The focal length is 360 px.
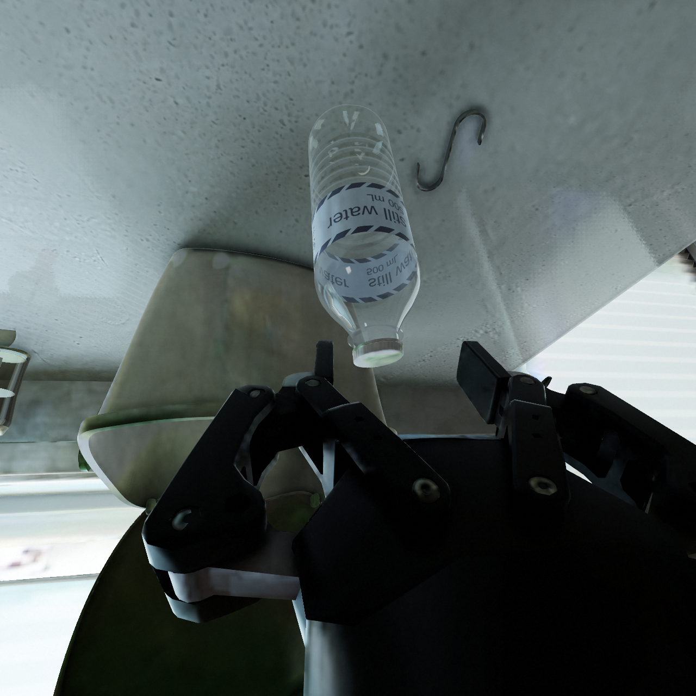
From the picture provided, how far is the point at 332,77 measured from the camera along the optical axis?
0.24 metres

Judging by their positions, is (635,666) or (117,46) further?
(117,46)

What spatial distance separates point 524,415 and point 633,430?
0.108 feet

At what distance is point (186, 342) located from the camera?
0.976 feet

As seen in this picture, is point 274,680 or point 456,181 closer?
point 456,181

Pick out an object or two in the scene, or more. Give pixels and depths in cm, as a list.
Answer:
- clear plastic water bottle [353,187]: 20.5 cm

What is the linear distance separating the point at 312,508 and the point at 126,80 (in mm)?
440

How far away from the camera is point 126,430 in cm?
33.7

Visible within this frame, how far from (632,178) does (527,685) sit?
434 mm

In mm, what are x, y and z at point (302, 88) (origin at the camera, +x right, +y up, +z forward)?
(-32, 181, 249)

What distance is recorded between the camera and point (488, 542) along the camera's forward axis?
71 mm

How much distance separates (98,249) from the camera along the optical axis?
1.196 feet

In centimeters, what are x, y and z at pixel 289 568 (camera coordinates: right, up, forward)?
(-1.2, -4.5, 7.3)

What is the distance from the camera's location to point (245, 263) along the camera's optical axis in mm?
367

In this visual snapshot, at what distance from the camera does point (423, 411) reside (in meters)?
0.72

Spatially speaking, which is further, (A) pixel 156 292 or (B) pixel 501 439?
(A) pixel 156 292

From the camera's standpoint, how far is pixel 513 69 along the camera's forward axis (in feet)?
0.81

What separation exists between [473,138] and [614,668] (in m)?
0.33
